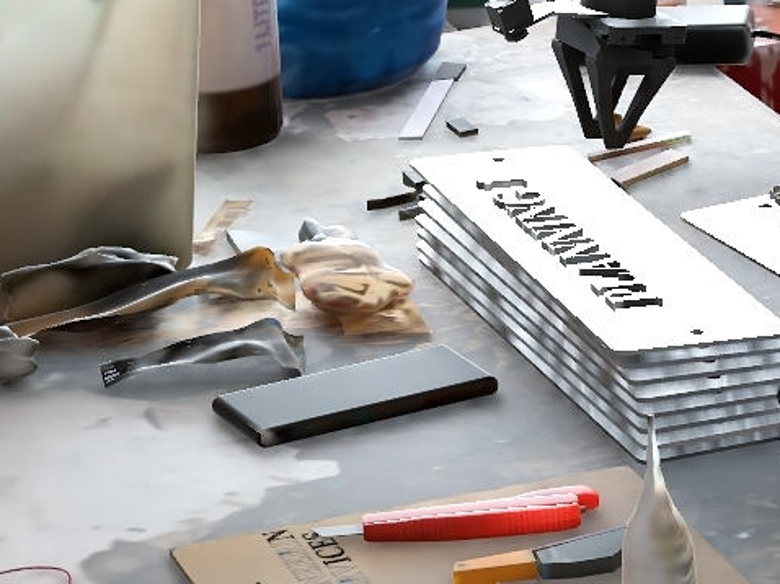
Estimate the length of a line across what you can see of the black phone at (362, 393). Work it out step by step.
Real span ≈ 17.0 cm
Endpoints: (230, 424), (479, 367)
Apparent span = sqrt((479 - 230)^2 + (424 - 367)^2) = 255 px
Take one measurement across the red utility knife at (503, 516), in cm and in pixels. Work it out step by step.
Real span ≈ 14.3 cm
Endpoints: (363, 535), (598, 504)
Apparent span = sqrt((598 - 363)^2 + (535 - 504)^2) = 237 px
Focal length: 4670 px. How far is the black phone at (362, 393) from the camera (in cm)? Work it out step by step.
Depth = focal length * real span / apparent span = 4670 * 17.0 / 255 = 311.3 cm
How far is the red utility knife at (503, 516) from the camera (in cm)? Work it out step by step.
Depth = focal length * real span / apparent span = 4670 * 14.3 / 237 = 281.8 cm
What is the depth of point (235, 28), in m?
3.501
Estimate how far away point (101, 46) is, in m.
3.163
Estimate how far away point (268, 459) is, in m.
2.929
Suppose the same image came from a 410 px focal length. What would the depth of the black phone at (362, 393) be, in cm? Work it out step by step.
Depth = focal length * real span / apparent span = 410 * 17.0 / 255 = 27.3 cm
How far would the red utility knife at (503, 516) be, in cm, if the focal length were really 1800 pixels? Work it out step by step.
Depth = focal length * real span / apparent span = 1800 * 14.3 / 237 = 108.6 cm
